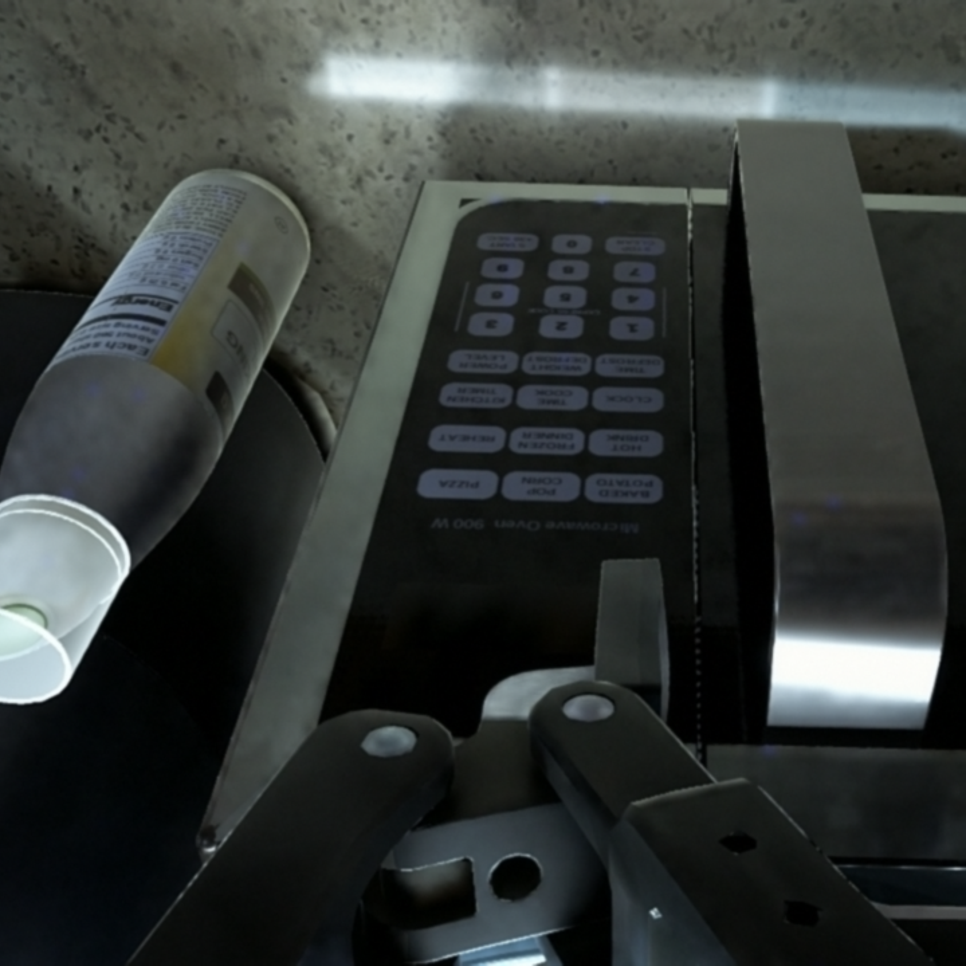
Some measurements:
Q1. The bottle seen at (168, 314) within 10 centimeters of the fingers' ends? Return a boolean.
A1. False

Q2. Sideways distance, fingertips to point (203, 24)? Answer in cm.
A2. Left: 17.9 centimeters

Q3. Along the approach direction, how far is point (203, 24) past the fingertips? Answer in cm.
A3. Approx. 27.4 centimeters

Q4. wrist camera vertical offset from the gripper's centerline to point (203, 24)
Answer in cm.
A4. Up: 8.1 centimeters

